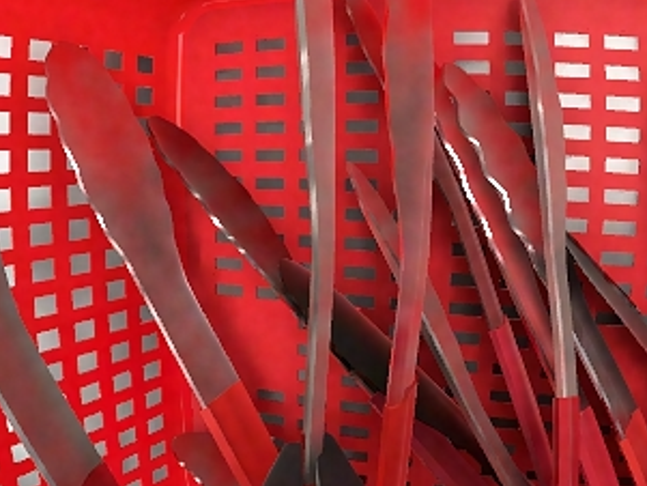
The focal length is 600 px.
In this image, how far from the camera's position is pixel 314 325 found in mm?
89

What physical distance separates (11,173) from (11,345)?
7.6cm

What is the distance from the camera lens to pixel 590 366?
15.1 centimetres

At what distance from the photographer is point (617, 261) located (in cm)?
17.8

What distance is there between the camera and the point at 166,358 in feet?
0.734

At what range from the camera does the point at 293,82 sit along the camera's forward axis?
0.201 m

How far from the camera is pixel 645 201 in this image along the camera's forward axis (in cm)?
17.0

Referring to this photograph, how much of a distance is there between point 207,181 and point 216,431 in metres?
0.084

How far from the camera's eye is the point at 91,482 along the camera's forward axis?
0.347ft

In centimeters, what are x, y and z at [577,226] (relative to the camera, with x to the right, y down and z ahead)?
(8.2, -0.5, 18.1)

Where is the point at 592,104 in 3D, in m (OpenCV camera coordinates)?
(0.085, -0.043, 0.172)

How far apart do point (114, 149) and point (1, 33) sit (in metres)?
0.051

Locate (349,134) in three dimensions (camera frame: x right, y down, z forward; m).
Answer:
(0.009, -0.036, 0.197)

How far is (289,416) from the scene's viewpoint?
217 millimetres

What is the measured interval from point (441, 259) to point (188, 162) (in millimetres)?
92

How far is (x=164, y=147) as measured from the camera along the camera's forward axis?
19.1cm

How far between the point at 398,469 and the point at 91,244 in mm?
120

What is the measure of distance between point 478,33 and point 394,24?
8.1 centimetres
